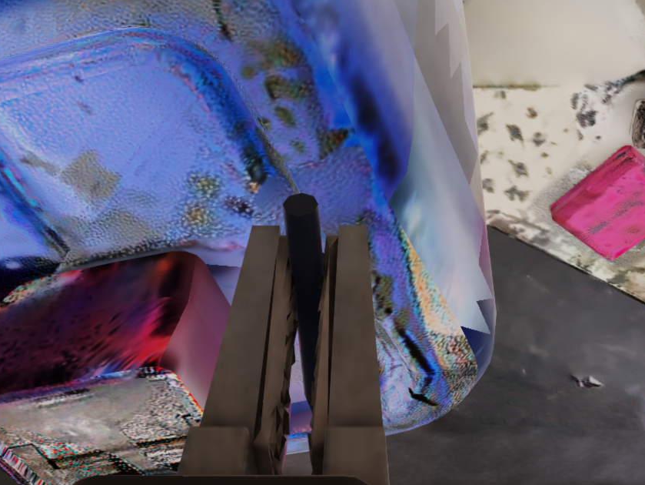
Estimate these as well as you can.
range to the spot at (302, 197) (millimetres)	126
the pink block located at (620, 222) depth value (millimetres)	729
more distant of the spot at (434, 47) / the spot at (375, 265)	spot at (434, 47)
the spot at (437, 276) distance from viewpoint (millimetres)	298
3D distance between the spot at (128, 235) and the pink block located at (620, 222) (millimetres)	549
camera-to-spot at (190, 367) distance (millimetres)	271
